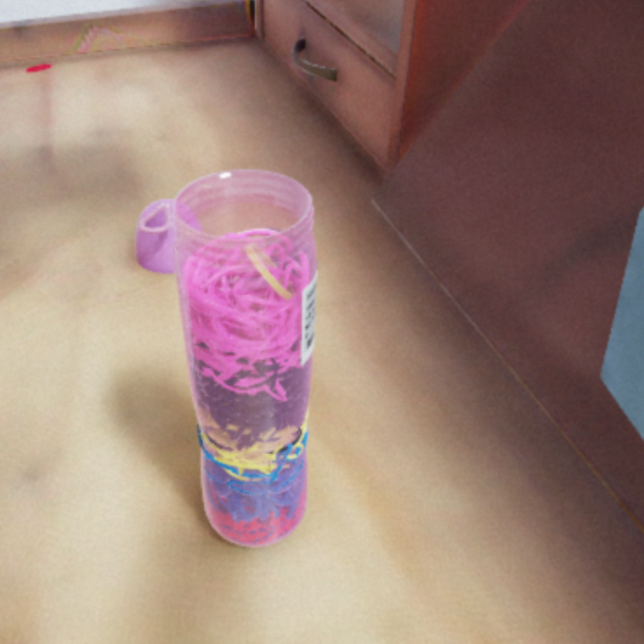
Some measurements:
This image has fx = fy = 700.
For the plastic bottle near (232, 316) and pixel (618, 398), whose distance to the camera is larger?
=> the plastic bottle near (232, 316)
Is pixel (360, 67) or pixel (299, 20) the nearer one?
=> pixel (360, 67)
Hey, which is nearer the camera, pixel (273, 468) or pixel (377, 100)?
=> pixel (273, 468)
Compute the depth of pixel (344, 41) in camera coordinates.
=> 18.0 in
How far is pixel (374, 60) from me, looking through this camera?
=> 16.7 in
